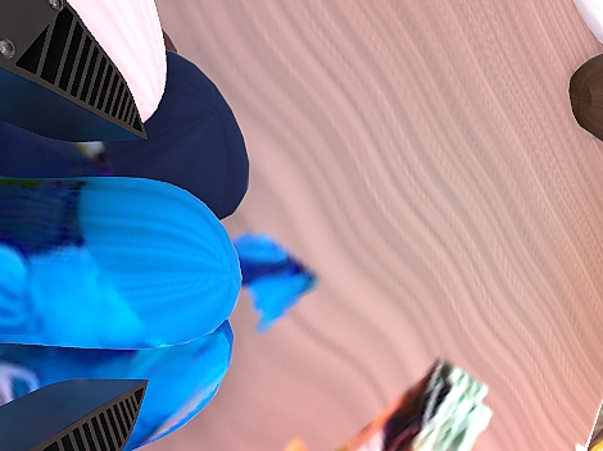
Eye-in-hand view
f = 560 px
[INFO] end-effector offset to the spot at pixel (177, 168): right by 0.3 inches, then up by 1.3 inches, then forward by 0.9 inches
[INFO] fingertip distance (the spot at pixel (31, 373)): 2.3 inches
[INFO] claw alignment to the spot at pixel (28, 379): left by 1.6 inches, then down by 1.6 inches
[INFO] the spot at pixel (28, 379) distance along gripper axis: 0.4 inches
